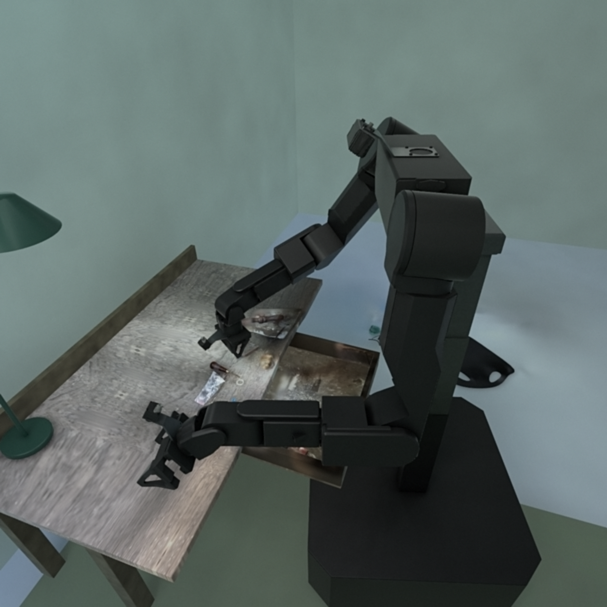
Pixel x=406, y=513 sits 115.8 cm from the camera.
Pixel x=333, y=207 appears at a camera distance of 105.2 cm.
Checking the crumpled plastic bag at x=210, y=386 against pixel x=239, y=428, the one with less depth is pixel x=239, y=428.
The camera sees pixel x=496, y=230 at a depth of 72.5 cm.
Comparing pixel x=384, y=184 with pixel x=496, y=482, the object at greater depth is pixel x=496, y=482.
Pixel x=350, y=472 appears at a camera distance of 126.3 cm.
